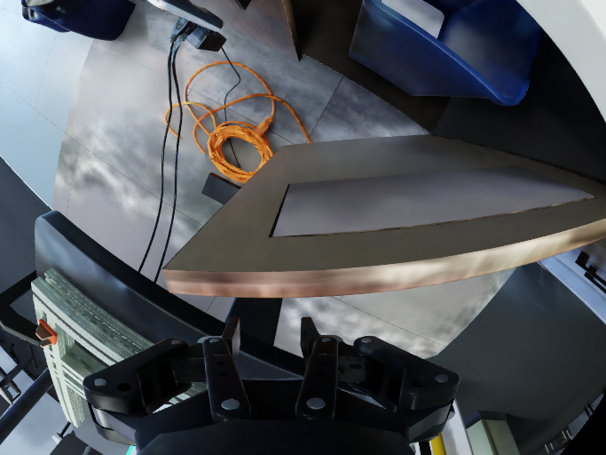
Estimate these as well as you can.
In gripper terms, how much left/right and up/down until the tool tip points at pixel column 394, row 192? The offset is 124 mm to the right and 98 mm up.
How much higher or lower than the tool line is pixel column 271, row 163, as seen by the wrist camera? Should be 178 mm up.
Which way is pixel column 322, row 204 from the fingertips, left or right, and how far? 49 mm to the right, more or less.
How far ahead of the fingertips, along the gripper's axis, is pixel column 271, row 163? Roughly 334 mm.
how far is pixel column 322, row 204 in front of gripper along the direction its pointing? Close to 76 mm.
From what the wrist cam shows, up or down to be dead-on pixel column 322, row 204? Go up to aim at pixel column 322, row 204.
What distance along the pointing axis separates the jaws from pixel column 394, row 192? 79 mm or so.
